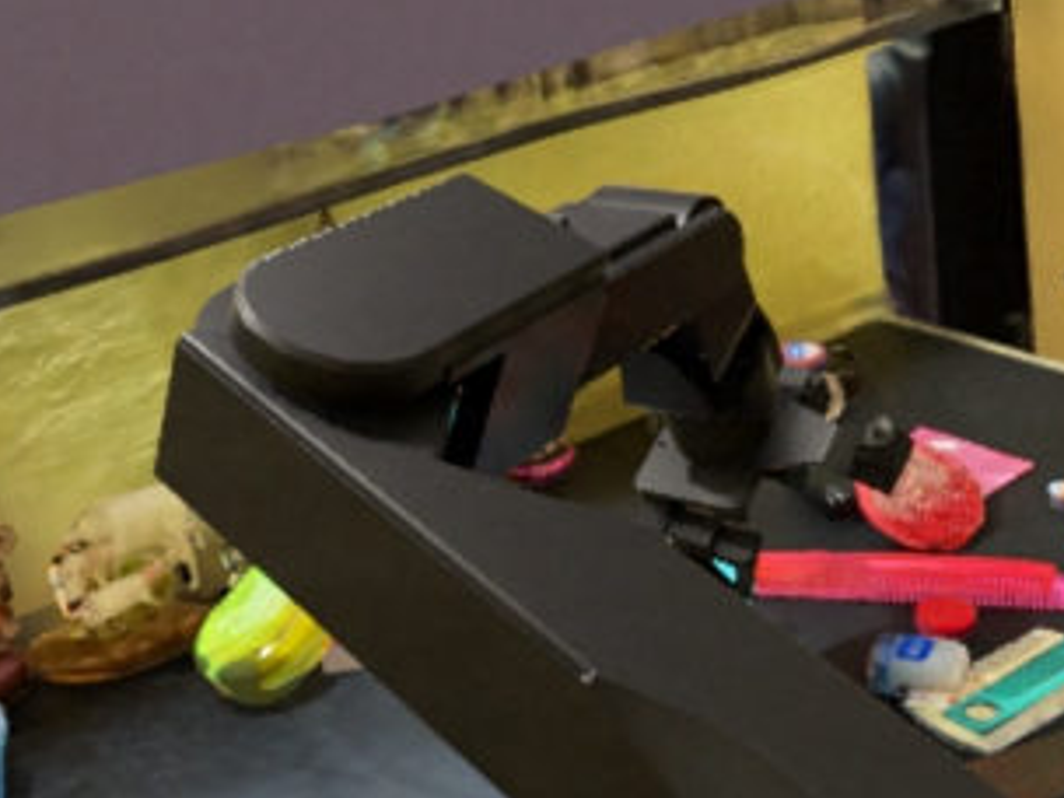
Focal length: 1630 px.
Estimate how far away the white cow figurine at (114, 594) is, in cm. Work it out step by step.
Physical span ≈ 10.8 cm
Edges: (85, 508), (139, 668)
Span in the image = √((139 - 85)² + (668 - 508)²) = 169 px
Distance = focal length × physical span / span in the image = 1630 × 10.8 / 169 = 104.2 cm
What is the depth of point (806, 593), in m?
1.020
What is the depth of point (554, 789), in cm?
49.6
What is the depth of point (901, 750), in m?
0.477
